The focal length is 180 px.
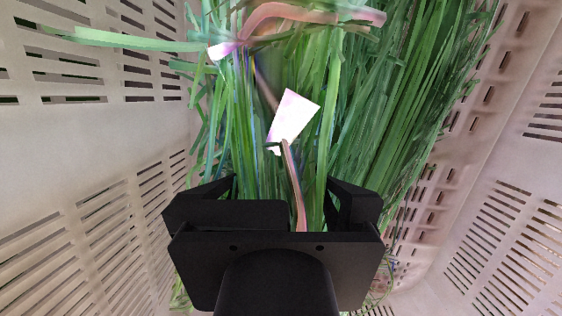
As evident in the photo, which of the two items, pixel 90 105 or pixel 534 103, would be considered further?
pixel 534 103

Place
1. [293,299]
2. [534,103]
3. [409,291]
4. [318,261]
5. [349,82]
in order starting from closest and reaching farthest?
1. [293,299]
2. [318,261]
3. [349,82]
4. [534,103]
5. [409,291]

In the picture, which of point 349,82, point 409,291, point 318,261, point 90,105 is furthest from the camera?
point 409,291

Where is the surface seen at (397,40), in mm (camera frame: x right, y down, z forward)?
(105, -105, 159)

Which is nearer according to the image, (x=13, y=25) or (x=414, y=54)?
(x=13, y=25)

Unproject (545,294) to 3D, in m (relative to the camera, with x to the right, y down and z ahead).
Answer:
(0.277, 0.143, 0.185)

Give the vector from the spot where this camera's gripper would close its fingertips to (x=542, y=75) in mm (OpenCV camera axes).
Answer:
(300, -113, 16)

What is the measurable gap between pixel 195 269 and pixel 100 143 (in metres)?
0.105

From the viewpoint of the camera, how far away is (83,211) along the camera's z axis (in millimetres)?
112

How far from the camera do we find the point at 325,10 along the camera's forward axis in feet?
0.353

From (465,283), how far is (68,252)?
1.452 feet

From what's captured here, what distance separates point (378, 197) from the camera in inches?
4.14

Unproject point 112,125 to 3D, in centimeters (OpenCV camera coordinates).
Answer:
(-11.8, -2.3, 12.4)

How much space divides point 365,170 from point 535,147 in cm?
19.9

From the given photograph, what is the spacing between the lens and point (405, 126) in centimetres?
17.7

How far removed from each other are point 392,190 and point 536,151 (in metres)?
0.175

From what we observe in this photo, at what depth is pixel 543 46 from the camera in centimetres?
20.0

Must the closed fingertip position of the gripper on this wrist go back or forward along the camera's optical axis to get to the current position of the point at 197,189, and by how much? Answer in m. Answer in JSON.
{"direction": "back", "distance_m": 0.067}

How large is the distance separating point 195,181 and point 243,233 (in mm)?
205

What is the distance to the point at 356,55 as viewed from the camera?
150 millimetres

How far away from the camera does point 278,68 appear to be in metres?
0.127

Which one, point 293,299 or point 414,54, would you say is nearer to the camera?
point 293,299

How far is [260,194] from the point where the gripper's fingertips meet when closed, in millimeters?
29

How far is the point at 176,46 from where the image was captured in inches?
4.54

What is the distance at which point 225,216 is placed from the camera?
0.316 feet

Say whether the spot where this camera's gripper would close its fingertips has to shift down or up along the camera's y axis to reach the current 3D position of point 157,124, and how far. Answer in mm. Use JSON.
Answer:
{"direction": "up", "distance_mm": 52}

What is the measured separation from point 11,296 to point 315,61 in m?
0.204
